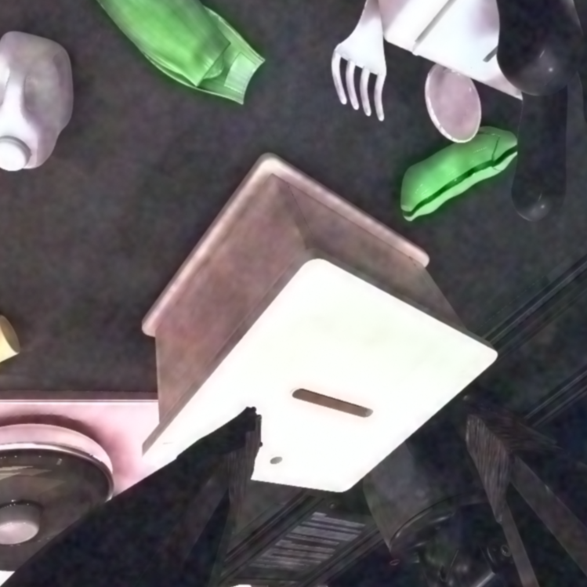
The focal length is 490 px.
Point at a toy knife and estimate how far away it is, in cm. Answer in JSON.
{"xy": [536, 130], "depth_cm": 17.3}
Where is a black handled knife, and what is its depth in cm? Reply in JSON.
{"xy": [538, 53], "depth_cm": 10.6}
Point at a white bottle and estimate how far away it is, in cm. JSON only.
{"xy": [32, 105], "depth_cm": 19.4}
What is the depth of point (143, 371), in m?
0.362
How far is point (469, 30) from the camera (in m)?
0.163
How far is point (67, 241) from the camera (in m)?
0.283
